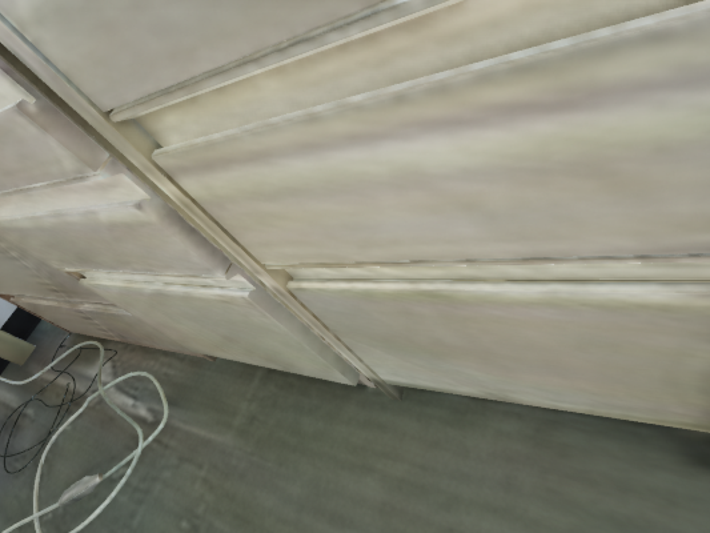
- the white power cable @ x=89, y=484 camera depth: 844 mm.
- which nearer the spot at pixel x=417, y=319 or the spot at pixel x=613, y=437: The spot at pixel x=417, y=319.
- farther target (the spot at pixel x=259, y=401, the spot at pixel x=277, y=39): The spot at pixel x=259, y=401.
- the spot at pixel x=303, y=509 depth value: 648 mm.
